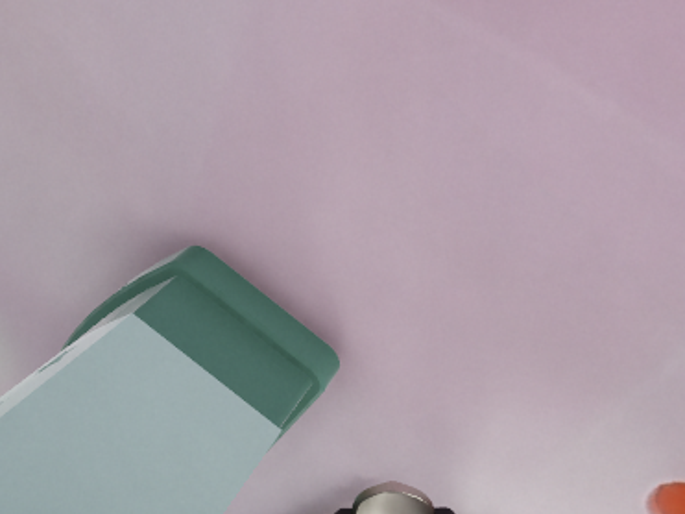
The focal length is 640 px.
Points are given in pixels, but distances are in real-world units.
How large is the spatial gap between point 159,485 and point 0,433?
0.093ft

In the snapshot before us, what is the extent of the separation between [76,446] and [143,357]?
2.1 cm

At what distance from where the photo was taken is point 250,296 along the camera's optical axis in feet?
0.504

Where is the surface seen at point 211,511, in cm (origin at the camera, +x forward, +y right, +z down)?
(12.6, -2.4, 4.8)

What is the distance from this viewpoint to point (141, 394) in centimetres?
13.3

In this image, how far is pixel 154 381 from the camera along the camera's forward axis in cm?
13.6

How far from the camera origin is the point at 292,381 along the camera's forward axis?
14.9 centimetres

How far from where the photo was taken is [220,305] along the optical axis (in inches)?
6.01

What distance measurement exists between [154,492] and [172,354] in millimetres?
29

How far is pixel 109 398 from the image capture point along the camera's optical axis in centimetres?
13.0

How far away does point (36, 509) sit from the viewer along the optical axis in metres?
0.115

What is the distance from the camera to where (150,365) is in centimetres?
13.7

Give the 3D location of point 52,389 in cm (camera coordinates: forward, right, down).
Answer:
(12.7, -5.4, 2.5)

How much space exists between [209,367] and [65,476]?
0.111 ft

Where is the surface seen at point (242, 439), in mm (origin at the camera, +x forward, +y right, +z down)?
(136, -20, 38)

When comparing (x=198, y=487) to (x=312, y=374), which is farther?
(x=312, y=374)

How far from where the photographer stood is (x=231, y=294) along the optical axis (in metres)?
0.152

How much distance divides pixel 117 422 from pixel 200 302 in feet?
0.108

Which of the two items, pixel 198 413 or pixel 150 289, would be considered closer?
pixel 198 413

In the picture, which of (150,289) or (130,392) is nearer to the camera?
(130,392)

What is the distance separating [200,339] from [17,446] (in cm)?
3.9
